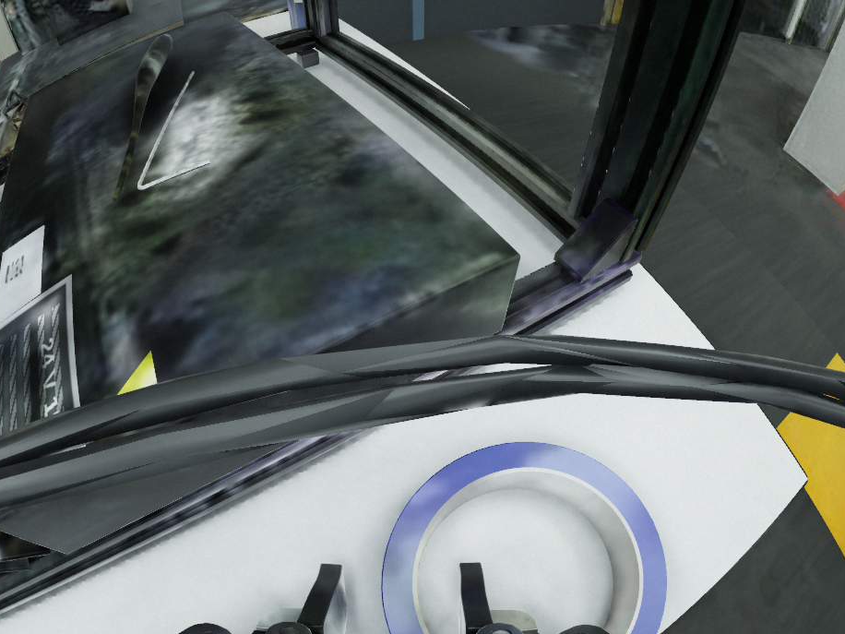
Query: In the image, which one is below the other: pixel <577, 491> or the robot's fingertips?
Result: the robot's fingertips
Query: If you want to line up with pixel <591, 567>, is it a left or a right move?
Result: right
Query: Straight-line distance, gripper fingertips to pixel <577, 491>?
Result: approximately 7.3 centimeters
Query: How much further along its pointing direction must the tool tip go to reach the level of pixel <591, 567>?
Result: approximately 1.9 centimeters
